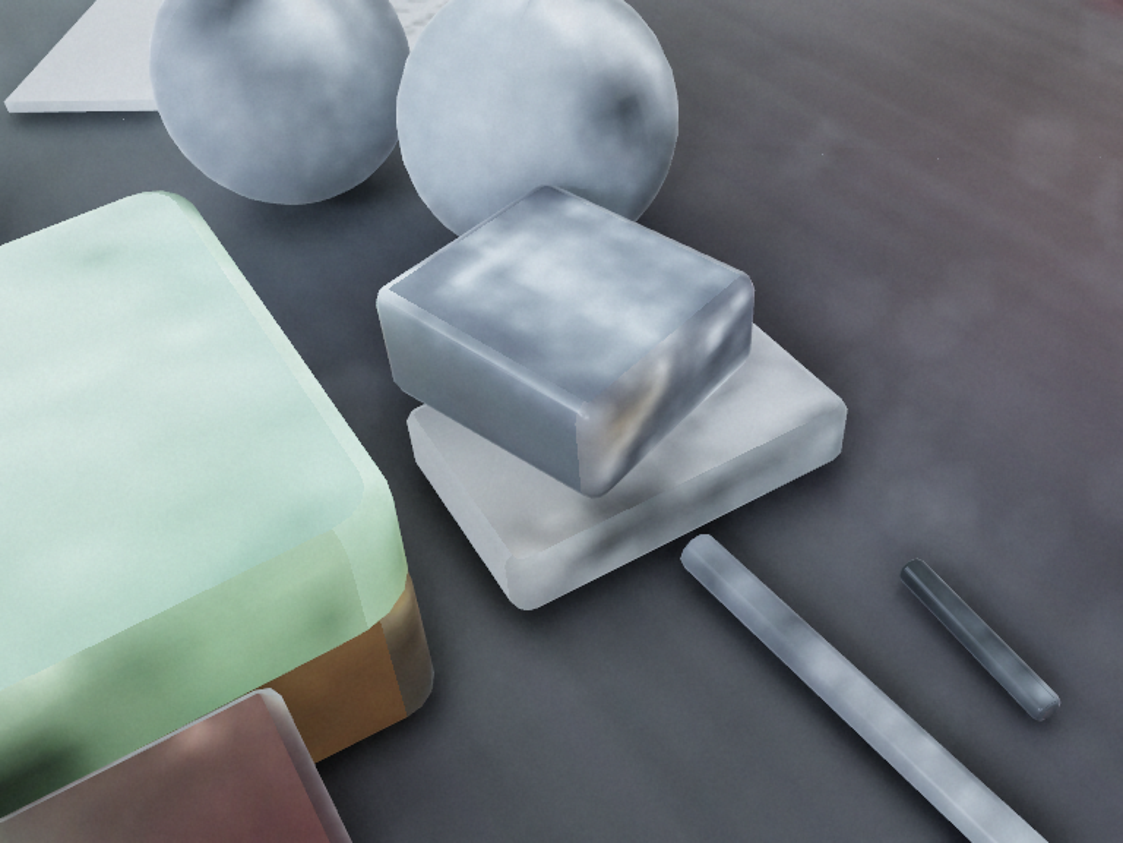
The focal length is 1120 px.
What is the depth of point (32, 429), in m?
0.150
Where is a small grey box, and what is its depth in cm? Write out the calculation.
Position in the image: (512, 351)
Edge pixels: (435, 252), (700, 405)
Span in pixels = √((700 - 435)² + (405 - 252)²) = 306 px
True span ≈ 5.1 cm
Depth = focal length × true span / span in pixels = 1120 × 5.1 / 306 = 18.7 cm
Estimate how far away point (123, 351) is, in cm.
16.1
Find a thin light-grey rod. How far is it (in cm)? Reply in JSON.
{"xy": [1006, 827], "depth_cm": 13.9}
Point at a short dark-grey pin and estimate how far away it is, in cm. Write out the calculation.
Position in the image: (970, 631)
Edge pixels: (903, 565), (1052, 714)
Span in pixels = √((1052 - 903)² + (714 - 565)²) = 211 px
True span ≈ 3.0 cm
Depth = focal length × true span / span in pixels = 1120 × 3.0 / 211 = 15.9 cm
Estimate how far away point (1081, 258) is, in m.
0.230
